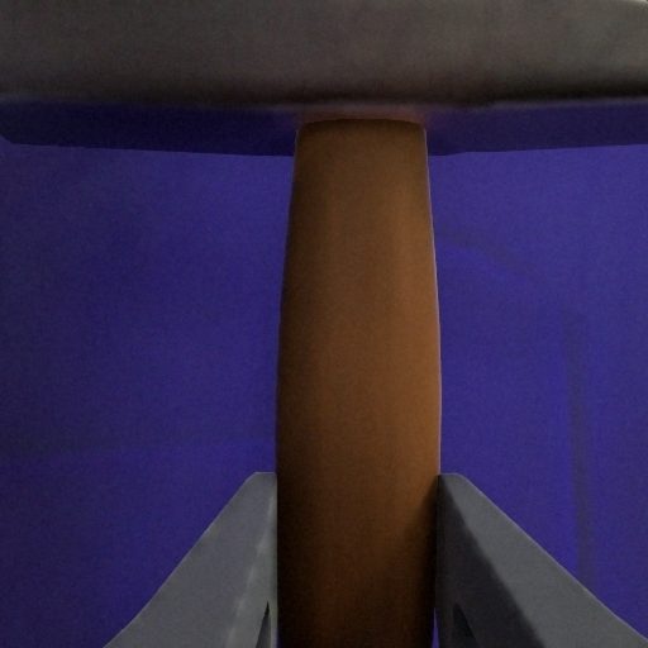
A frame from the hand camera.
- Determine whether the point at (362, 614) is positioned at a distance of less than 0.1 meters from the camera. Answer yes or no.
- yes
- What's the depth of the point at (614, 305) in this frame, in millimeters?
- 167 millimeters
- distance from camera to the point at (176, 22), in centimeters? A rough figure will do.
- 8 centimeters
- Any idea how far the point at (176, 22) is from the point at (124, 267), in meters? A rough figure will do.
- 0.06 meters
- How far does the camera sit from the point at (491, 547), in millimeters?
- 60 millimeters
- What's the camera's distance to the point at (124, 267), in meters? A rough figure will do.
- 0.13 meters
